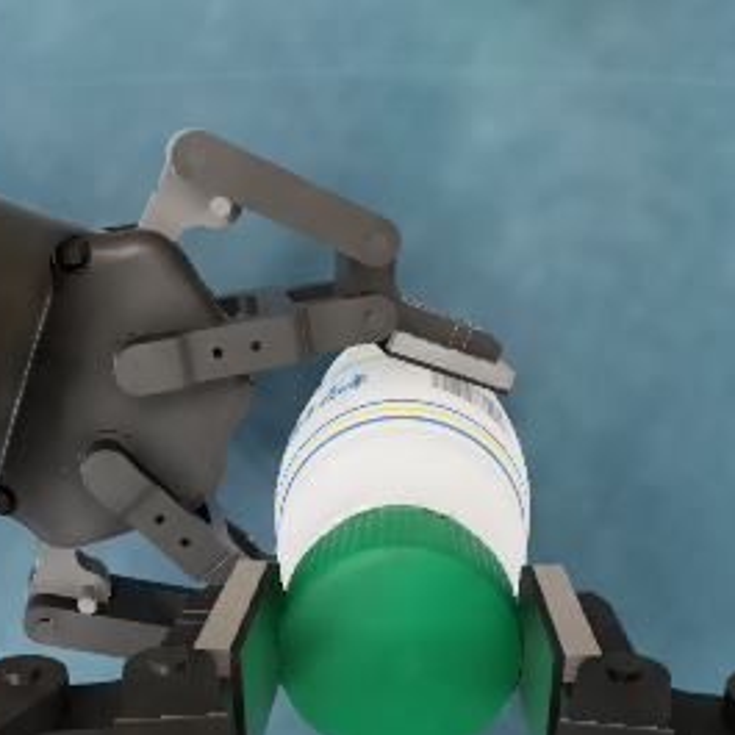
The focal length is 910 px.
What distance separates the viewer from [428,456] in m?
0.18

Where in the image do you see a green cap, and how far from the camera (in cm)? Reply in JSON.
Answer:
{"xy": [392, 608], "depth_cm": 14.0}

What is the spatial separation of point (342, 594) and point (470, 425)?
70 millimetres

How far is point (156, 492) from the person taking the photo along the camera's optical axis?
0.21 meters

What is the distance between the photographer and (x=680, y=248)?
1.062 ft

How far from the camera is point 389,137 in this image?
323 millimetres

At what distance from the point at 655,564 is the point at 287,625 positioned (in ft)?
0.79

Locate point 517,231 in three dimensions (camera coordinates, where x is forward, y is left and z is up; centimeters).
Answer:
(32.6, -5.5, 5.0)

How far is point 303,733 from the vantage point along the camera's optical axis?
14.29 inches

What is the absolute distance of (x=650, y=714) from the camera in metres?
0.10

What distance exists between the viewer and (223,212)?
0.666 ft

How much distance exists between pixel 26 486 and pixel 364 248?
0.10 metres

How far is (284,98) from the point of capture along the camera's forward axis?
32.3 cm

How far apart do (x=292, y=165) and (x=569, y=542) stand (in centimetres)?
17.9

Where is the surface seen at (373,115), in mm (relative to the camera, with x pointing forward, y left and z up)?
(322, -2, 92)
